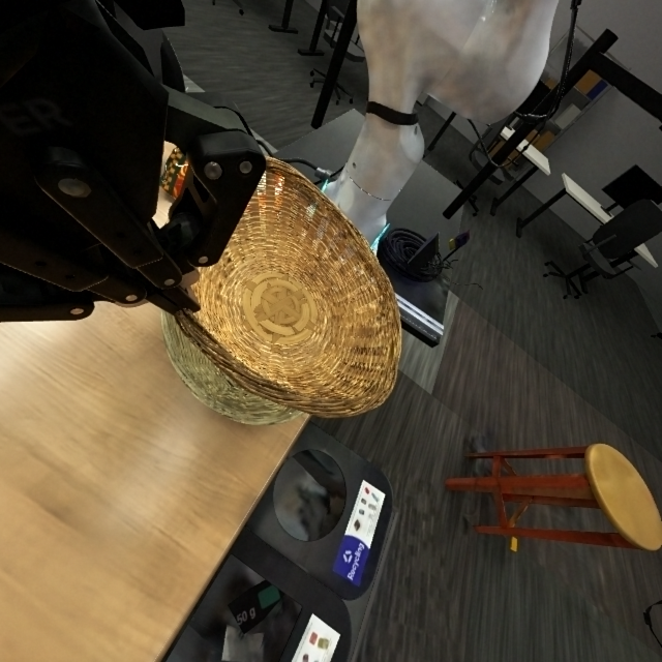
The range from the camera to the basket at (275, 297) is 24.5 cm.
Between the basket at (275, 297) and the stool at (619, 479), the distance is 145.2 cm.
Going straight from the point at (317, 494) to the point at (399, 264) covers 81.4 cm.
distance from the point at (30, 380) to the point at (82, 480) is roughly 8.6 cm
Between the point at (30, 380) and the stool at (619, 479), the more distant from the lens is the stool at (619, 479).
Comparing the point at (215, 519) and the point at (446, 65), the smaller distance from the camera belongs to the point at (215, 519).
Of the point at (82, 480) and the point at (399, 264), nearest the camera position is the point at (82, 480).
